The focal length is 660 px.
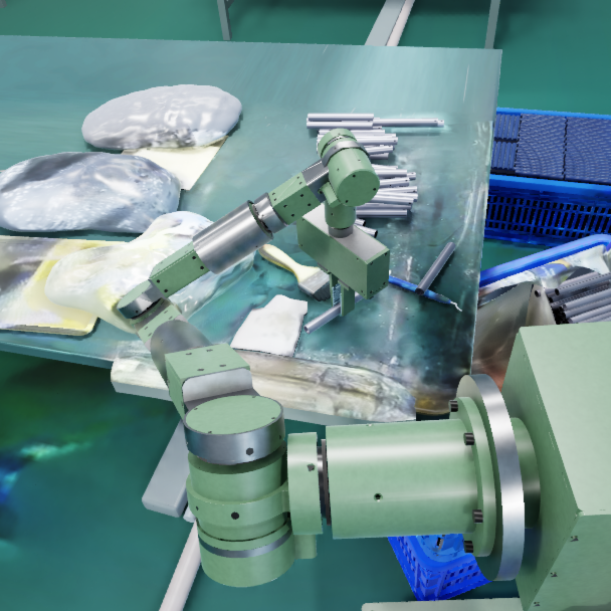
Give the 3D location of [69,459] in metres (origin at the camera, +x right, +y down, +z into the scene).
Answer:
(-0.677, 0.442, 1.845)

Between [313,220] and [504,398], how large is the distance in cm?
44.5

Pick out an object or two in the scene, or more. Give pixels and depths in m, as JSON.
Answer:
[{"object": "blue basket", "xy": [524, 264], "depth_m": 1.390}, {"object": "grey bag", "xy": [107, 204], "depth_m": 1.229}]

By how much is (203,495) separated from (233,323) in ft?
1.88

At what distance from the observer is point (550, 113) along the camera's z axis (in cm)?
235.7

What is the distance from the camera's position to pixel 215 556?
21.17 inches

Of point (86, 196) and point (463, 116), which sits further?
point (463, 116)

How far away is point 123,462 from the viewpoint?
71.95 inches

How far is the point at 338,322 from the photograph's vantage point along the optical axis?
107.0 cm

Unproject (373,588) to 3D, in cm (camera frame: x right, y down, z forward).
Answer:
(16.0, 67.2, 155.6)

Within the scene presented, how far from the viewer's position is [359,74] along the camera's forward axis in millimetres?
1603

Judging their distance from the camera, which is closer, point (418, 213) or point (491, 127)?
point (418, 213)

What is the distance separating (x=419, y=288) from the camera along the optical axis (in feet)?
3.56

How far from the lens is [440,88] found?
1531 mm

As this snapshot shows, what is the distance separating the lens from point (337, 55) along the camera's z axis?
167.7cm

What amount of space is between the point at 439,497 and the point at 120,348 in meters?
0.69

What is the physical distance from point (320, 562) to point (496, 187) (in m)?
1.30

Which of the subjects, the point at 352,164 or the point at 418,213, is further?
the point at 418,213
